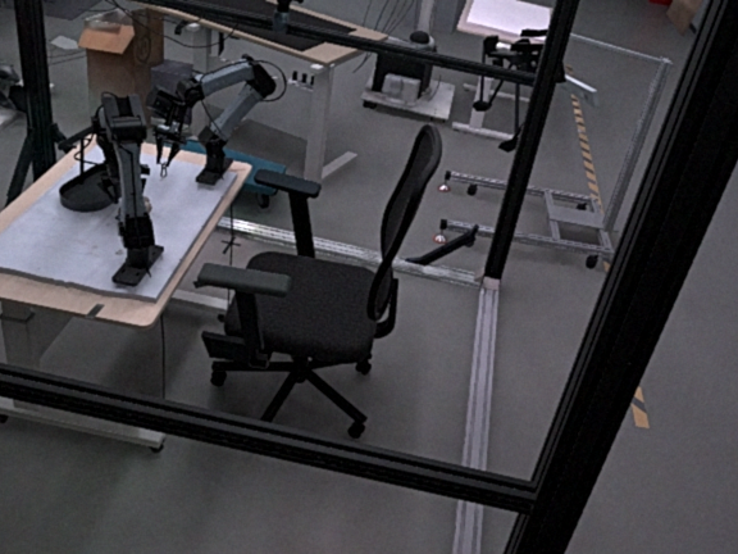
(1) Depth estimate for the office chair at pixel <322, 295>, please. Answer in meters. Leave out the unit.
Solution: 2.57
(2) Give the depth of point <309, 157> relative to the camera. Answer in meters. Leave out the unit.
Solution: 3.99
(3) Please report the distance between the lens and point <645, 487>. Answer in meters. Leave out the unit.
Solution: 2.66
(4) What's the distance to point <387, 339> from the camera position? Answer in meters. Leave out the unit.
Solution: 3.14
